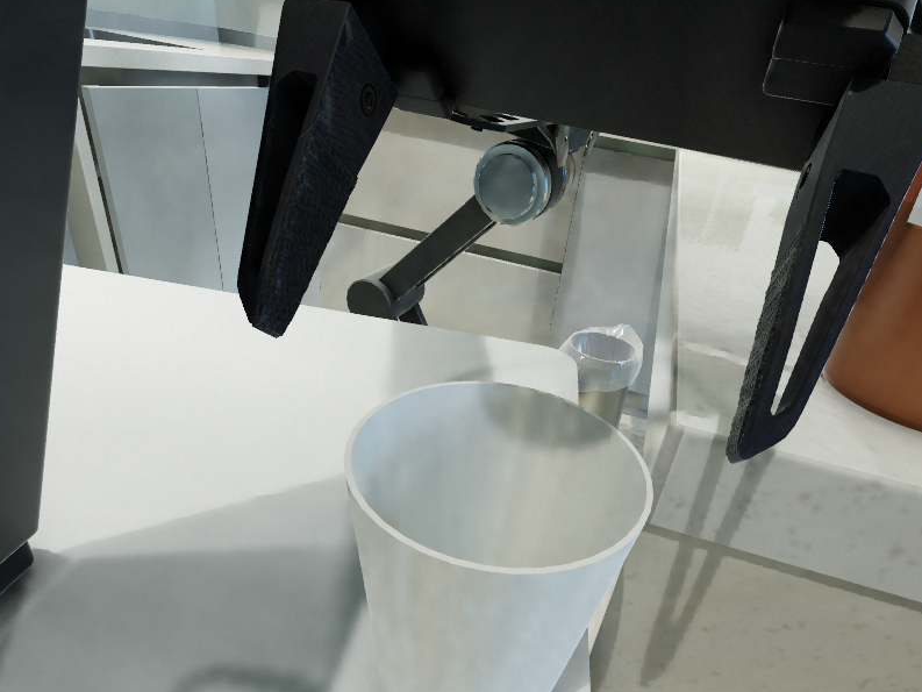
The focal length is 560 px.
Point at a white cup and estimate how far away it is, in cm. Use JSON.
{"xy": [485, 534], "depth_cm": 19.5}
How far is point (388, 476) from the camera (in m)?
0.162
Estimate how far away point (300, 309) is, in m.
0.415
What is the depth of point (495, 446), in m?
0.180
